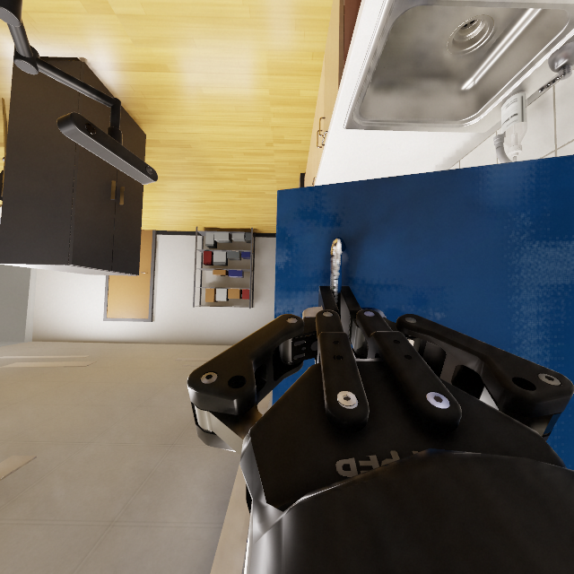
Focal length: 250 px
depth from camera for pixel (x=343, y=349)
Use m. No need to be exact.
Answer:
0.09 m
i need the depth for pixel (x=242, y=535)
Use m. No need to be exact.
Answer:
1.14 m
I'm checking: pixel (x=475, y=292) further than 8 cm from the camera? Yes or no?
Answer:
Yes
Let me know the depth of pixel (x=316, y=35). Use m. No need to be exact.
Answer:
1.44 m
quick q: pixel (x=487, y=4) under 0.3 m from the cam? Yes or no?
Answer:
No
